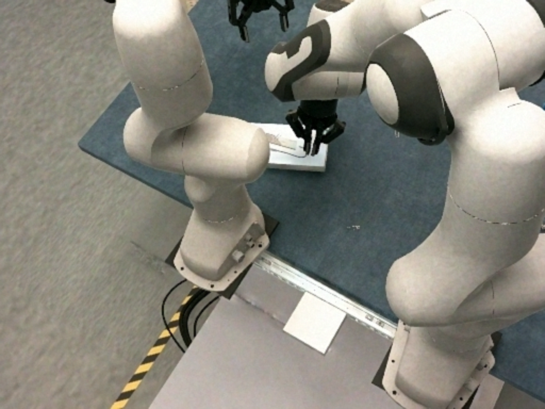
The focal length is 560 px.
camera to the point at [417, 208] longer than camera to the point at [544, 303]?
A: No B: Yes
B
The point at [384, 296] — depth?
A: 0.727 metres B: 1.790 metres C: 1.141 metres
C
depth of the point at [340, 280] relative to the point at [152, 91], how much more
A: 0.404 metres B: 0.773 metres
A
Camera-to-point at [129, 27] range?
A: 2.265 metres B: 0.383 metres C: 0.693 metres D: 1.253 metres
C
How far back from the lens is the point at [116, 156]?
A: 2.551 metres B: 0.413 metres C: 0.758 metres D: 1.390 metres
D
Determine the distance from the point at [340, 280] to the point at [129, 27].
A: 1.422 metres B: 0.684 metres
B
